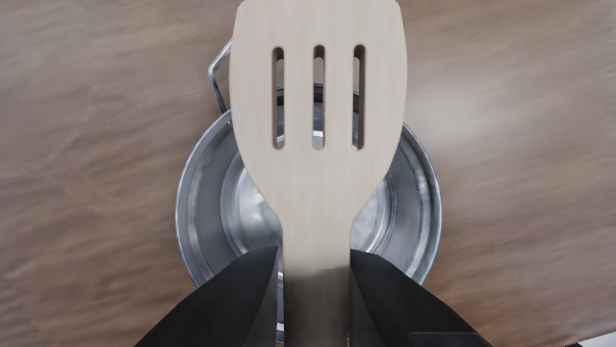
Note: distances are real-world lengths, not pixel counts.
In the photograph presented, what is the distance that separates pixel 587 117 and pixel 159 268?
23.1cm

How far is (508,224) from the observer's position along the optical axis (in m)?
0.115

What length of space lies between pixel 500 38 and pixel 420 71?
0.043 meters

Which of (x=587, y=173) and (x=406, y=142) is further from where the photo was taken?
(x=587, y=173)

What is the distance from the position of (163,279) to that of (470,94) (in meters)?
0.182

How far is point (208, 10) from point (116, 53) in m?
0.049

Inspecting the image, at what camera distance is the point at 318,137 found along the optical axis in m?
0.110

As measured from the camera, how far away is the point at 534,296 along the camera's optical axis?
0.387 feet

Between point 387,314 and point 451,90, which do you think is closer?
point 387,314

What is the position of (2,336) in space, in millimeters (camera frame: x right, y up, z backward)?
(-160, -86, -117)

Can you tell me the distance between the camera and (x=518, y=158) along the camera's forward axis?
4.46 inches

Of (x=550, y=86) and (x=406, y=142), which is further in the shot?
(x=550, y=86)

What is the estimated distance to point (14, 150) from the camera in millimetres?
111

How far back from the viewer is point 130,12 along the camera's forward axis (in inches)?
4.24

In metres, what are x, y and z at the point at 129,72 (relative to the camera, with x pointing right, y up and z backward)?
(-0.087, 0.049, -0.109)

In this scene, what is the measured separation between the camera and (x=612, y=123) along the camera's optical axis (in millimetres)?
113

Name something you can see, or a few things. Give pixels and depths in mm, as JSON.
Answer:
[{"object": "wooden spatula", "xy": [330, 199], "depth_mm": 54}]

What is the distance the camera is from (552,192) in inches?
4.51
